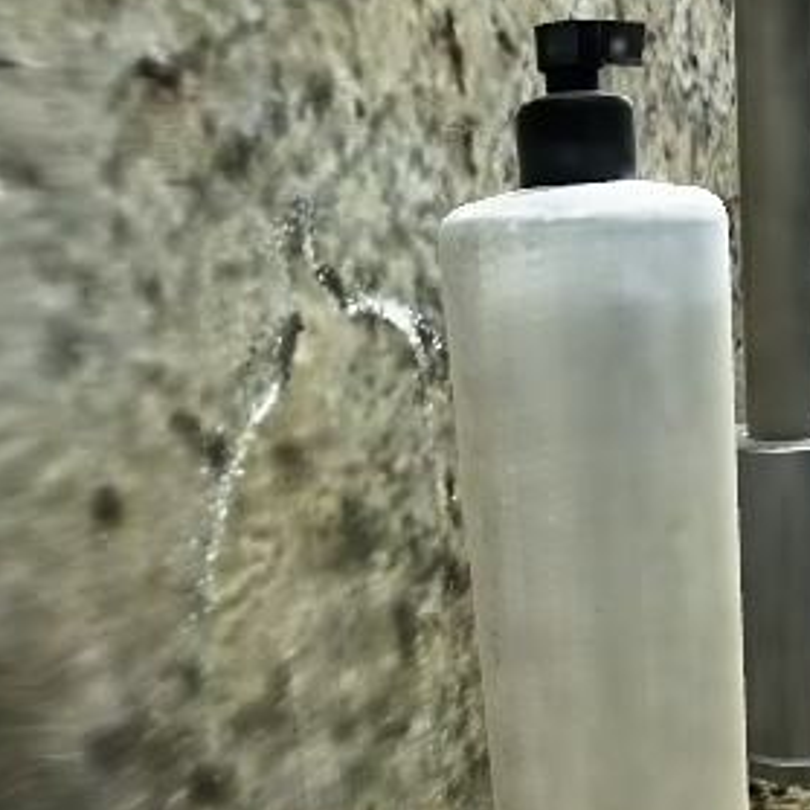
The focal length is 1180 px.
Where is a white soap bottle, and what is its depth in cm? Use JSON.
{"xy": [628, 329], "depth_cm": 22.7}
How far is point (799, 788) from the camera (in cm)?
36.0
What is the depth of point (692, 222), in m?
0.229
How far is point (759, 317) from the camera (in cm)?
34.2
